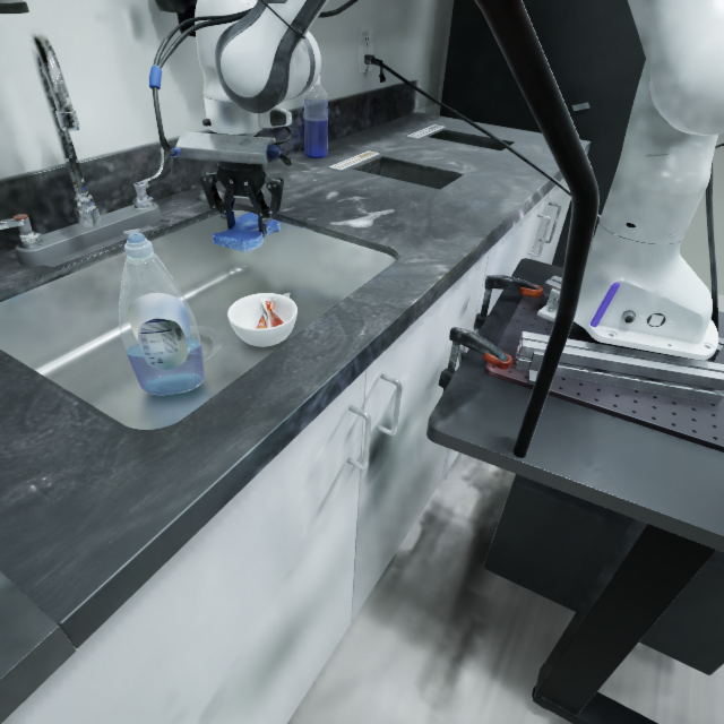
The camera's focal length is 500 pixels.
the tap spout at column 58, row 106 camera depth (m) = 0.612
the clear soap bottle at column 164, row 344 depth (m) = 0.701
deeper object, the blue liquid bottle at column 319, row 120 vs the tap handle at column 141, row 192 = blue liquid bottle
